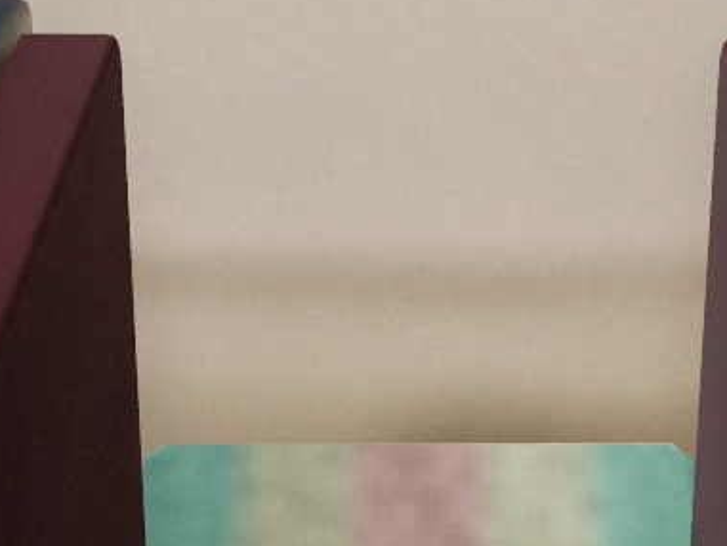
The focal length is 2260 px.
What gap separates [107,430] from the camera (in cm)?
6.9

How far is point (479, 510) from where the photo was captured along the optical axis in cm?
8.2

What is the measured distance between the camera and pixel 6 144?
6.2cm

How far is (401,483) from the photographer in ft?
0.27

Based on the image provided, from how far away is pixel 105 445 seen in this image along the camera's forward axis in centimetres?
6.9

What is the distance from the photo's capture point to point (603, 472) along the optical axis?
83 mm
